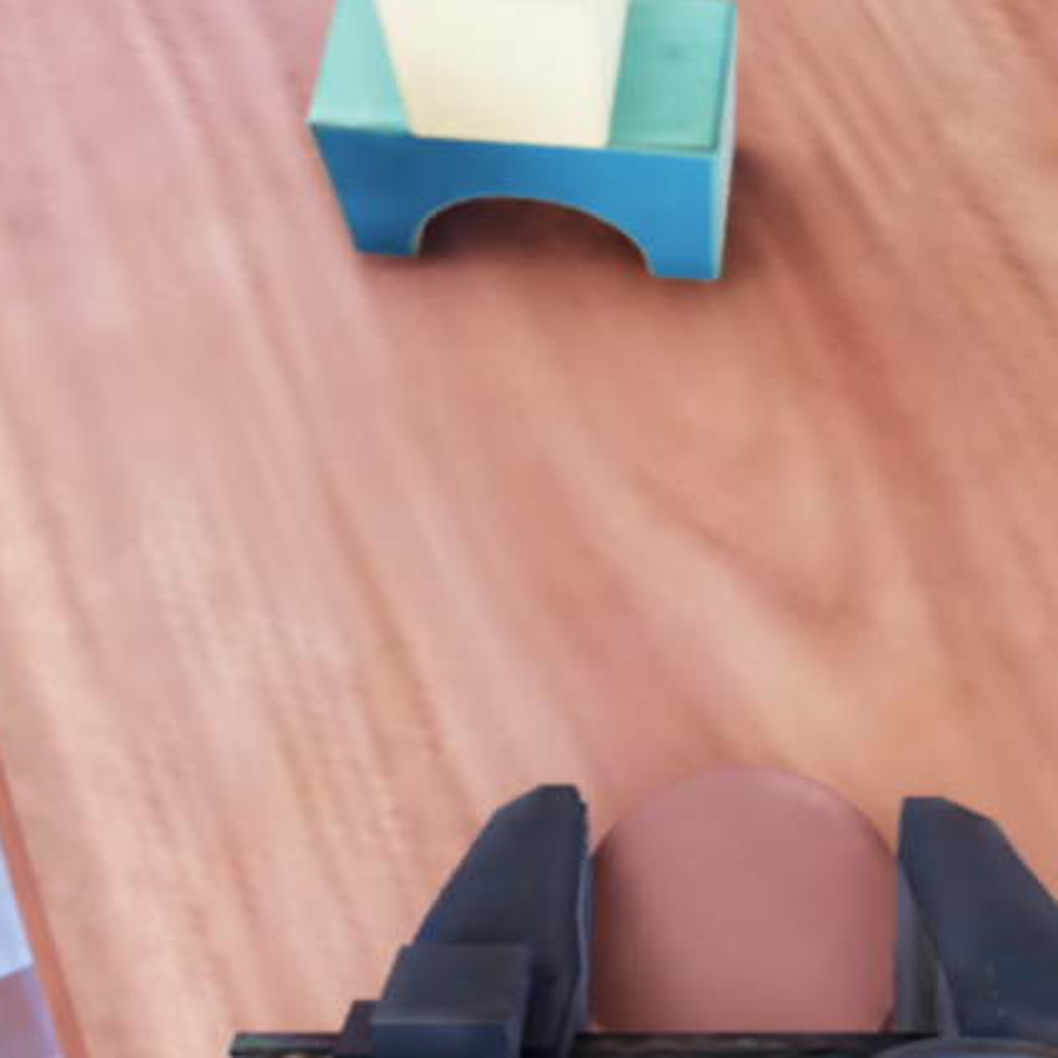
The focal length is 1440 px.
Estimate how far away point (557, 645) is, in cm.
21.4
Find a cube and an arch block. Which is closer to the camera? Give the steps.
Cube: pixel (522, 38), depth ≈ 18.9 cm
Arch block: pixel (665, 114), depth ≈ 21.1 cm
Compare the depths: 18.9 < 21.1
Answer: cube
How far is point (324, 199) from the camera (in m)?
0.243
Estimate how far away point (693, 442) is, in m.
0.227
